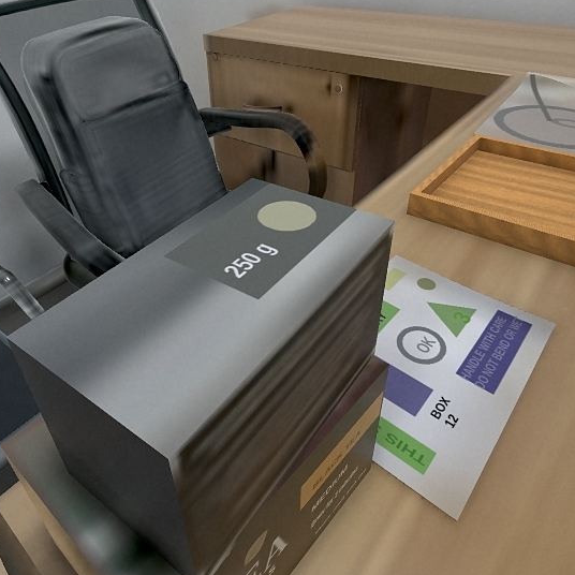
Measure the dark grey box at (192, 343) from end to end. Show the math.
Real size ~ 14.6 cm
Opposite edges: (86, 489), (302, 193)
Size in pixels = sqrt((302 - 86)**2 + (489 - 193)**2) = 366 px
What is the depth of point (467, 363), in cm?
35.5
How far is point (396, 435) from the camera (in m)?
0.311
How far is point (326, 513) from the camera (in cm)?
26.0
